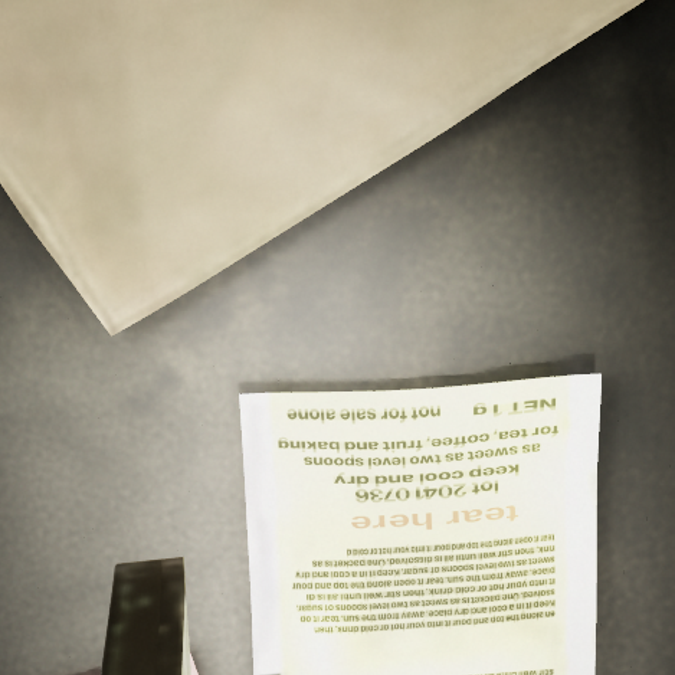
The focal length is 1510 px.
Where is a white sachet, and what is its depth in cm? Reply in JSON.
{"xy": [415, 531], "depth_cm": 23.9}
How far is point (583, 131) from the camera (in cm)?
22.6
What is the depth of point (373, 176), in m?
0.227
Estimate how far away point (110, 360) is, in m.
0.234
